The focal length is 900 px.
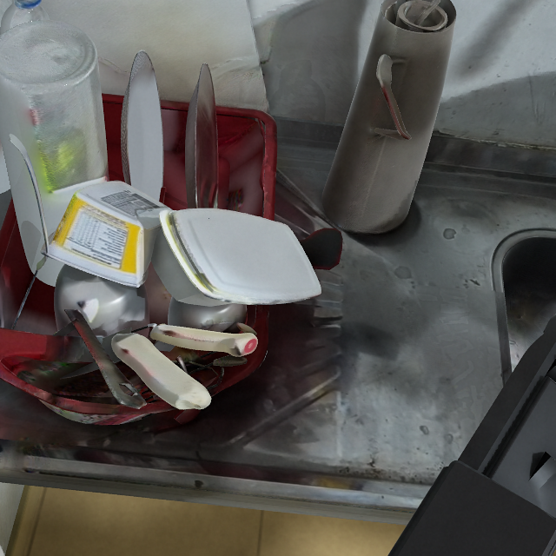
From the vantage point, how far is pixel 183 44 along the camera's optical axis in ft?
3.489

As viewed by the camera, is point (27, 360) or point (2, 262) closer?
point (27, 360)

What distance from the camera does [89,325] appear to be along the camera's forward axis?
2.932 ft

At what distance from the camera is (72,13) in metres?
1.043

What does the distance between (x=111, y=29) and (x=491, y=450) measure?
2.248 ft

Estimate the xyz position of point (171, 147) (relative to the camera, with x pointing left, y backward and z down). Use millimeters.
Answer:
(136, -1145, -167)

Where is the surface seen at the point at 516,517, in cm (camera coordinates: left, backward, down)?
(-15.3, -57.5, 15.3)

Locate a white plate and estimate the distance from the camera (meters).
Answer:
(138, 172), 1.039 meters

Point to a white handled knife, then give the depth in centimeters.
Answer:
[124, 347], 84.0 centimeters

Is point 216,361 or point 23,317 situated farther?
point 23,317

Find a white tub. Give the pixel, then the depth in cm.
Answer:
(220, 268), 83.1 cm

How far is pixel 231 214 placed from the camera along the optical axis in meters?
0.886

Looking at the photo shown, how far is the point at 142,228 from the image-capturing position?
2.826 ft

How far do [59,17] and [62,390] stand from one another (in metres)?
0.441

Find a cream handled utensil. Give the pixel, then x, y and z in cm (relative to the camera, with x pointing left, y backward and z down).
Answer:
(246,341), at (2.9, -81.8, 5.8)

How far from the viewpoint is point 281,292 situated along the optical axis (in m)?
0.847

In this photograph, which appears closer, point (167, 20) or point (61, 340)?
point (61, 340)

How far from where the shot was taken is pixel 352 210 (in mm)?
1073

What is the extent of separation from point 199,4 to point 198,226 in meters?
0.310

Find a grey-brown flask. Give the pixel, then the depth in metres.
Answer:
(360,182), 1.039 metres

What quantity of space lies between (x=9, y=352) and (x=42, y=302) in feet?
0.412

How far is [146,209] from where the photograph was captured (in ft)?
2.932
